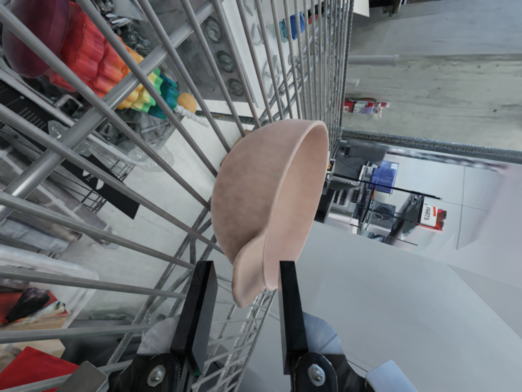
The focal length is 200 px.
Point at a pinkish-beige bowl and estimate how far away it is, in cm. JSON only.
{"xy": [258, 236], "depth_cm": 9.3}
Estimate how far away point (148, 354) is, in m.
0.068
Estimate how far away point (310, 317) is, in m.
0.078
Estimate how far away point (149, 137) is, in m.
0.564
